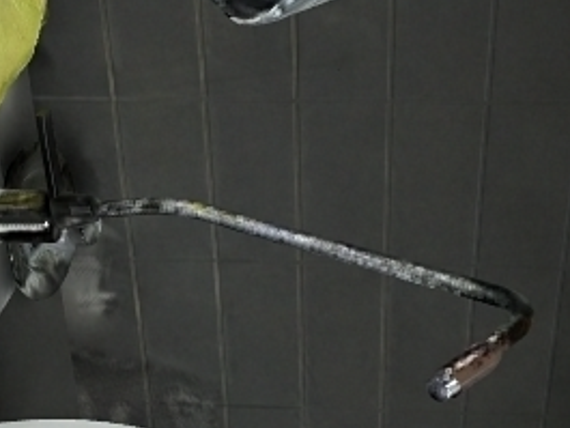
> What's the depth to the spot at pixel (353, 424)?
around 61.3 cm
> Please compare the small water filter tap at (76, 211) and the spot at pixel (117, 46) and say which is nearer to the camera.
the small water filter tap at (76, 211)
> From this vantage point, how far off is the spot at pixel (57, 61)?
around 52.7 cm
